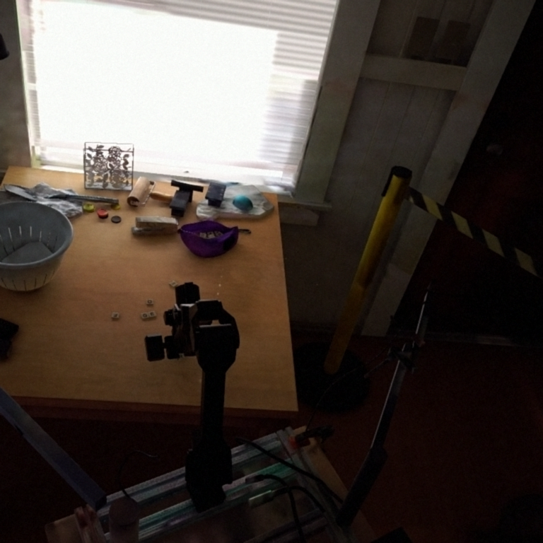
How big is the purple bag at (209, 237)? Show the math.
True size ≈ 17.5 cm
Edges: (184, 243), (238, 232)
Size in pixels = √((238 − 184)² + (243 − 232)²) = 55 px
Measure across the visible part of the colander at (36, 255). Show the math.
True size ≈ 24.3 cm
Edges: (36, 202), (36, 289)
Size in pixels = 289 − 202 = 87 px
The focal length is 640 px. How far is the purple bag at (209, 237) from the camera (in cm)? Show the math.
Distance = focal length × true size / size in pixels = 640 × 17.5 / 55 = 203.6 cm
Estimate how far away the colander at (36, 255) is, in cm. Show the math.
Distance = focal length × true size / size in pixels = 640 × 24.3 / 87 = 178.8 cm
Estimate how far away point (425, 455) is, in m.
2.426
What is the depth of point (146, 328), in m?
1.689
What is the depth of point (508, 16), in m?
1.859
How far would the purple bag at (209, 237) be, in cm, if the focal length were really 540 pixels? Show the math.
Distance = focal length × true size / size in pixels = 540 × 17.5 / 55 = 171.8 cm
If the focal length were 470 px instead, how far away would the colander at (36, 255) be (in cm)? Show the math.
Distance = focal length × true size / size in pixels = 470 × 24.3 / 87 = 131.3 cm
